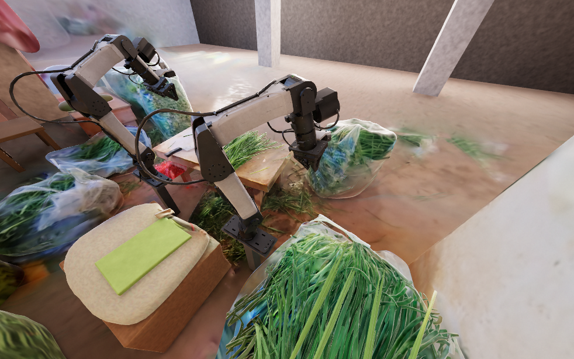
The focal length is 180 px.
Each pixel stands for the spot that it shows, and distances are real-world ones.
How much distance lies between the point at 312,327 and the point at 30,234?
1334mm

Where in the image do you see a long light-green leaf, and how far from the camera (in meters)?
(349,279), 0.380 meters

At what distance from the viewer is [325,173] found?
111.2cm

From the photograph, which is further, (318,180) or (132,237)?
(318,180)

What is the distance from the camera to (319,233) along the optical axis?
482 millimetres

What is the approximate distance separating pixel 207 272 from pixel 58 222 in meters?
0.81

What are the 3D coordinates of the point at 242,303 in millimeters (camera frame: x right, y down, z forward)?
(-113, 315, 450)

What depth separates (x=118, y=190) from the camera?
106.8 centimetres

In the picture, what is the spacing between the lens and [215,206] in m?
1.11

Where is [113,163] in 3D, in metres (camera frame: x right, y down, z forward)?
(-1.276, -0.118, 1.285)

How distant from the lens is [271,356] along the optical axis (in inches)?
13.17

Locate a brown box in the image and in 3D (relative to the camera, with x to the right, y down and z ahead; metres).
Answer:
[163,323], at (-0.413, 0.481, 0.591)

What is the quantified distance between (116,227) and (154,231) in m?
0.16

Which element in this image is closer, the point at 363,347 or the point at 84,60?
the point at 363,347

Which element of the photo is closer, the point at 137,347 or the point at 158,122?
the point at 137,347

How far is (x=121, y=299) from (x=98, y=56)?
0.78 meters

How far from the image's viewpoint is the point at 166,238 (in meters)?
0.65

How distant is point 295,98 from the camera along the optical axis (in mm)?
377

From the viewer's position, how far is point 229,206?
3.681ft
